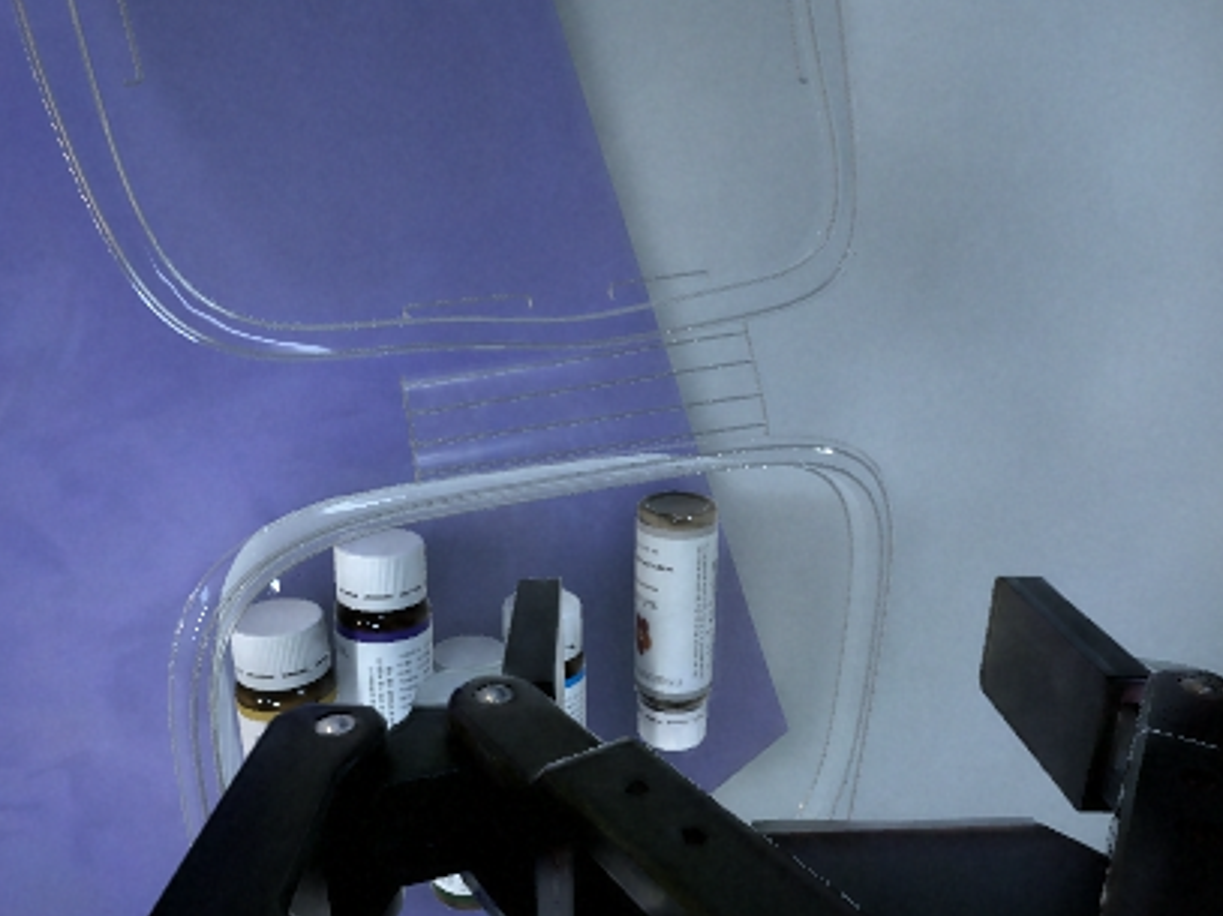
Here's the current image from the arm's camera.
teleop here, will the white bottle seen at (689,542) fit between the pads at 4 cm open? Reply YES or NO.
YES.
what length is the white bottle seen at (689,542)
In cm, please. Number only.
6.5
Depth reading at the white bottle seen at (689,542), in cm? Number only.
26.9
